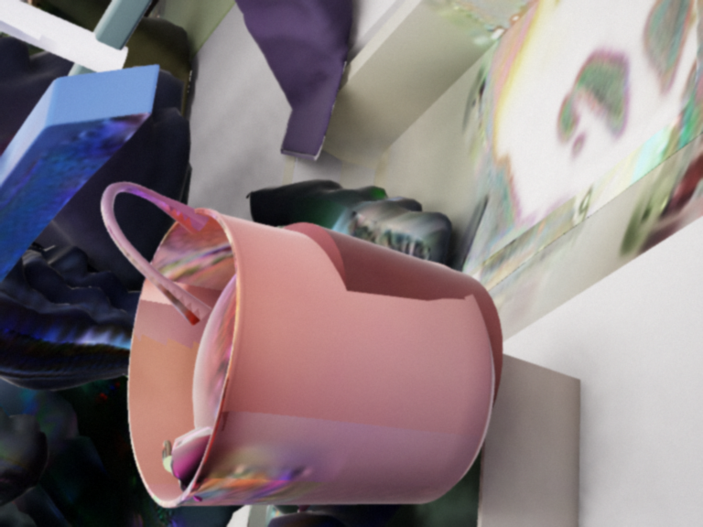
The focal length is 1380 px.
[INFO] farther from viewpoint the reddish container at (411,385) vs point (12,422): point (12,422)
[INFO] dist the reddish container at (411,385) to the thread stand at (116,94): 168 mm
[INFO] Euclidean distance point (196,351) to point (12,422): 390 mm
[INFO] sensor-to-point (116,409) distance: 1117 mm
[INFO] depth at the thread stand at (116,94): 544 mm
[INFO] point (542,18)/point (181,264) closer to camera: point (181,264)
[INFO] camera-nearest of point (127,23) and point (314,62): point (127,23)
[INFO] point (196,351) distance from lens: 679 mm
